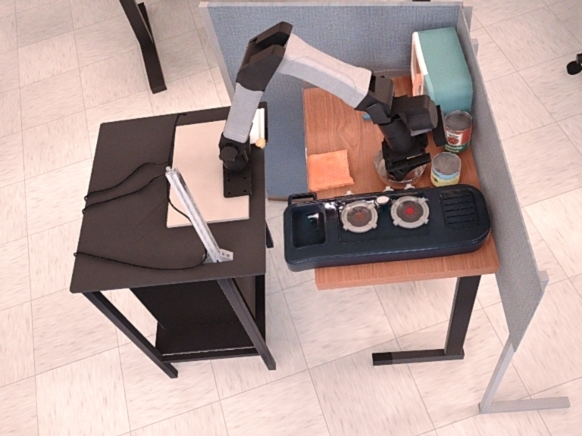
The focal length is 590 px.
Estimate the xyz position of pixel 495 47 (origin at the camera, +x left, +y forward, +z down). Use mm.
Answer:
(-891, 2584, -742)

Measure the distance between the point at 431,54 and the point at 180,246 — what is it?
754 millimetres

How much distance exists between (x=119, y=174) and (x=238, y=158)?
1.142 feet

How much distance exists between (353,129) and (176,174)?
0.588 m

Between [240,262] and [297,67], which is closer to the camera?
[297,67]

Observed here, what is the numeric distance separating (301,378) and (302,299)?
281 mm

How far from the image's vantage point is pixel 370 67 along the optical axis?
1.652 metres

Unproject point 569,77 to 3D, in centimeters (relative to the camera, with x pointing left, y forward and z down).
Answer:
(-113.9, 243.2, -57.5)

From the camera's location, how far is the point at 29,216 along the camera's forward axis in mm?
2474

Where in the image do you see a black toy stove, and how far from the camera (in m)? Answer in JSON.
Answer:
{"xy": [333, 223], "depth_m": 1.331}

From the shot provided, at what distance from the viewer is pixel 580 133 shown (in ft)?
7.473

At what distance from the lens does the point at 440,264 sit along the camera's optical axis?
1288 millimetres

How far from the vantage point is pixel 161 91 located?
2.749m

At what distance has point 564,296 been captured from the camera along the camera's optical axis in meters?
1.946

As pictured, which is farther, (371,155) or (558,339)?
(558,339)

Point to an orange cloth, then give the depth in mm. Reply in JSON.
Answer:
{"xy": [338, 175], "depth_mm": 1443}

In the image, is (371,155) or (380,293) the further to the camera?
(380,293)

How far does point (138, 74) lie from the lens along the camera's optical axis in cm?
284.1

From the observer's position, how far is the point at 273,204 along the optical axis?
2317 mm
